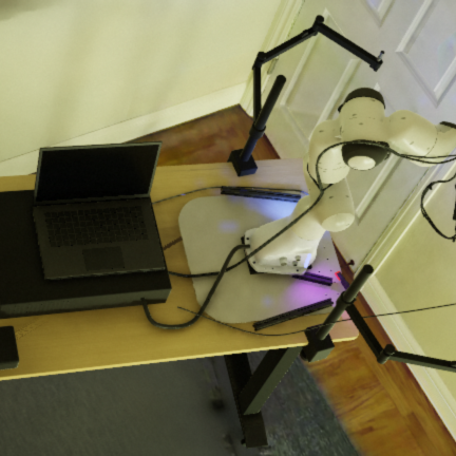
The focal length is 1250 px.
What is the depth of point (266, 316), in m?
3.600
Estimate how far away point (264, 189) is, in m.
3.835
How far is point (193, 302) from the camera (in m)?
3.572
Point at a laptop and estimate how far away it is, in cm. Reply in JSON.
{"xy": [74, 254], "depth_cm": 343.7}
